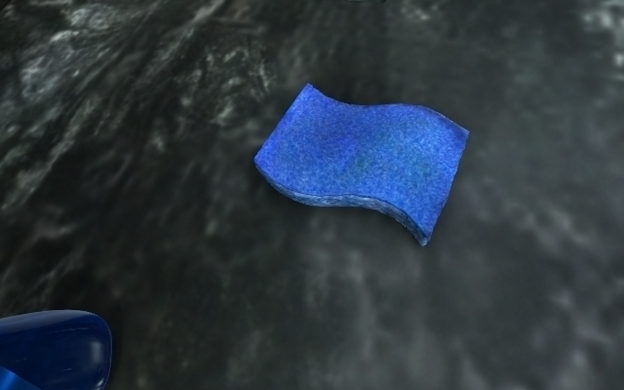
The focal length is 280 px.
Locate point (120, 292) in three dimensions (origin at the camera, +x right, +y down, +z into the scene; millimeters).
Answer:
(-117, 59, 168)

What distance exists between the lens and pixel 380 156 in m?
0.15

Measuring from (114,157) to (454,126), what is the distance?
9.34 inches

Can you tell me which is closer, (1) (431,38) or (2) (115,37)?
(1) (431,38)

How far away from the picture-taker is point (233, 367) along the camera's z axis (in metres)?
0.14

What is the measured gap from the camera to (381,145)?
0.514 feet

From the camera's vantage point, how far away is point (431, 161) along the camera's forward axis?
0.15 meters

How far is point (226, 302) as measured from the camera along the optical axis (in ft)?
0.52

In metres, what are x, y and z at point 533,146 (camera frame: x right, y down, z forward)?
(0.134, -0.029, 0.166)

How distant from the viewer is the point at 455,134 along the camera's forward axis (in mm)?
155

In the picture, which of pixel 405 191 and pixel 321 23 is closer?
pixel 405 191

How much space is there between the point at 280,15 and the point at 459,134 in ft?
0.62

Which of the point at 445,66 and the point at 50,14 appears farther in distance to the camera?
the point at 50,14

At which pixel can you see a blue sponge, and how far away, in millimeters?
[308,163], 160 millimeters

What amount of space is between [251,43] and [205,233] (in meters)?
0.17

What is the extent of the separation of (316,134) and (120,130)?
0.537ft

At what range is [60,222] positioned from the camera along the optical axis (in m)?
0.19

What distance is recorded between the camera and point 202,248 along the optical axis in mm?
172
